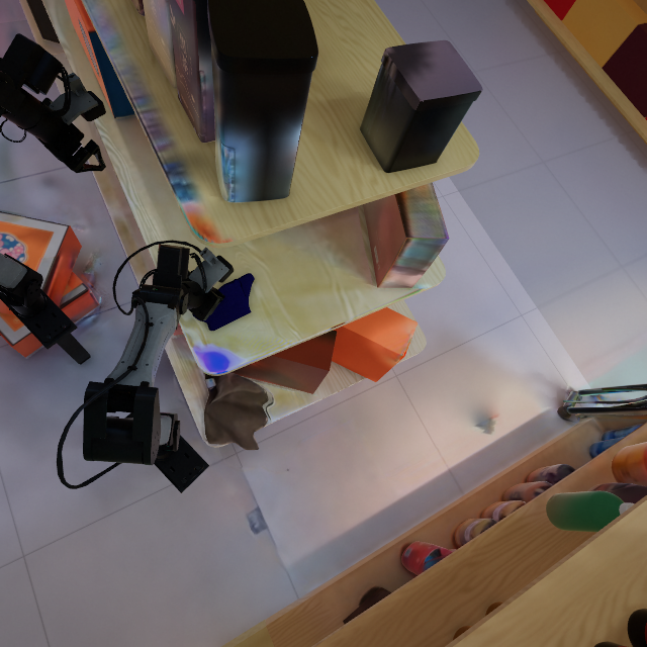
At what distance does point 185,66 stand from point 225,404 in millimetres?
857

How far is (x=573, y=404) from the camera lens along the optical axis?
5.338 feet

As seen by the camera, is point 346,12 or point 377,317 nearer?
point 346,12

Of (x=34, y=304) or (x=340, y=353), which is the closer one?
(x=34, y=304)

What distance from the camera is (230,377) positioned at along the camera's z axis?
1313 mm

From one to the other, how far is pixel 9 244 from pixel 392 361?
1.136 m

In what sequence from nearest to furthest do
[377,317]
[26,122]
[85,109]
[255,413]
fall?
[26,122] → [85,109] → [377,317] → [255,413]

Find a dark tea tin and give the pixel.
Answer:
[266,163]

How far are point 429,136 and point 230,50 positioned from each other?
0.389 m

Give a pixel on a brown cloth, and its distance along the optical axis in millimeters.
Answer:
(226, 418), 1291 millimeters

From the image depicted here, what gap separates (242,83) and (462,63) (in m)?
0.394

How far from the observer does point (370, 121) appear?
0.814 m

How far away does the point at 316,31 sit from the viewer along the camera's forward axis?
93.9cm

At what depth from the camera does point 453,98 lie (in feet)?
2.290

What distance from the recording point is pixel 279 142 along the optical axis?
2.096ft

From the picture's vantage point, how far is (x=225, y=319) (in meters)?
1.045

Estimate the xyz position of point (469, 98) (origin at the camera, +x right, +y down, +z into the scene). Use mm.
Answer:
(230, -355, 714)

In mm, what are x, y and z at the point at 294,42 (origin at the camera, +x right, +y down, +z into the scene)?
(-34, -328, 529)

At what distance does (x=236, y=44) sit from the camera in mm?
510
